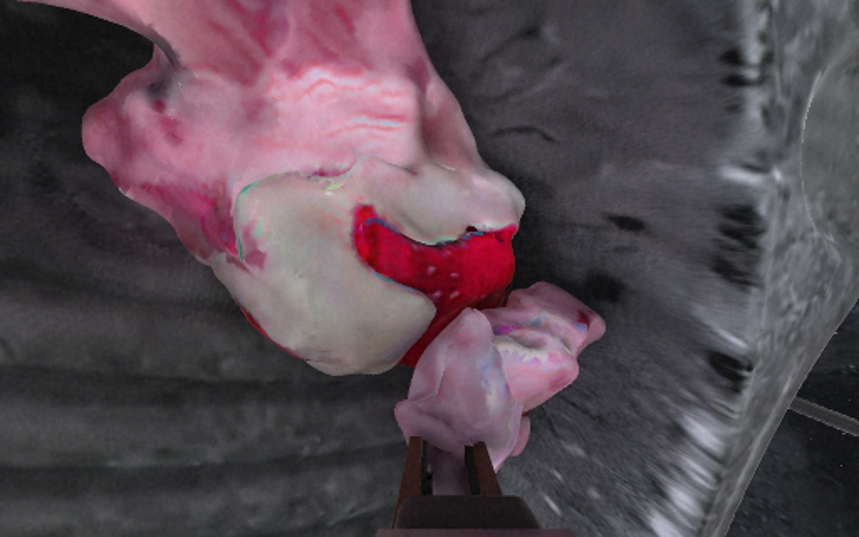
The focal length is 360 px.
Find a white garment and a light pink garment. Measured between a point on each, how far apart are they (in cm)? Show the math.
White garment: pixel (333, 311), depth ≈ 12.1 cm
Light pink garment: pixel (473, 361), depth ≈ 13.4 cm
Difference in the image plane ≈ 5.3 cm
Depth difference = 13.4 - 12.1 = 1.3 cm
Distance = √(difference in the image plane² + depth difference²) = √(5.3² + 1.3²) = 5.5 cm
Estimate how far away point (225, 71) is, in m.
0.13
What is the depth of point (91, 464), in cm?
12.4
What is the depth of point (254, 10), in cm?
11.9
